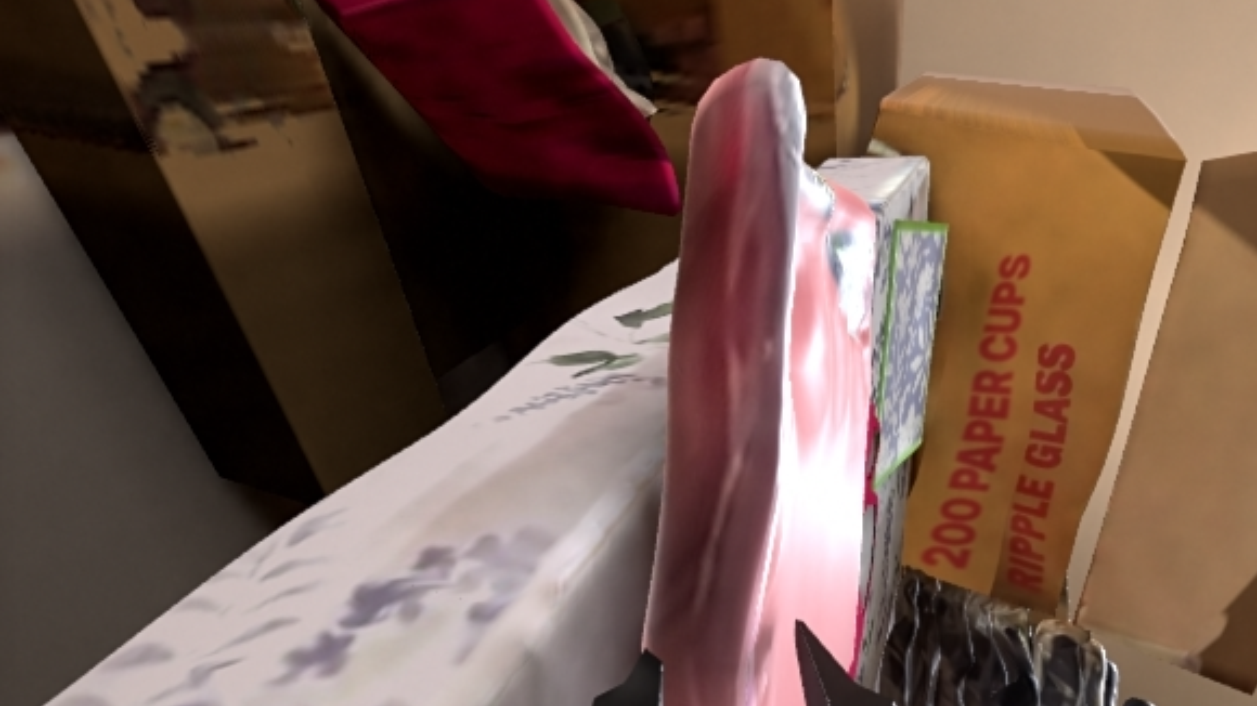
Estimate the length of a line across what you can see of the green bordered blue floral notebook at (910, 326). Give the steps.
Actual span: about 20.8 cm
Edges: (896, 467), (921, 220)
Apparent span = sqrt((921 - 896)^2 + (467 - 220)^2) = 248 px
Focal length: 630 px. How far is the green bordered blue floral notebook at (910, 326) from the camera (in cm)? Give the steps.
Depth = focal length * actual span / apparent span = 630 * 20.8 / 248 = 52.8 cm
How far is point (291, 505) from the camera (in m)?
0.801
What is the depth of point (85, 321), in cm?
59.9
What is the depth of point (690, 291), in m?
0.127
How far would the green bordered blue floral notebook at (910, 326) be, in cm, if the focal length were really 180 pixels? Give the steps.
Depth = focal length * actual span / apparent span = 180 * 20.8 / 248 = 15.1 cm
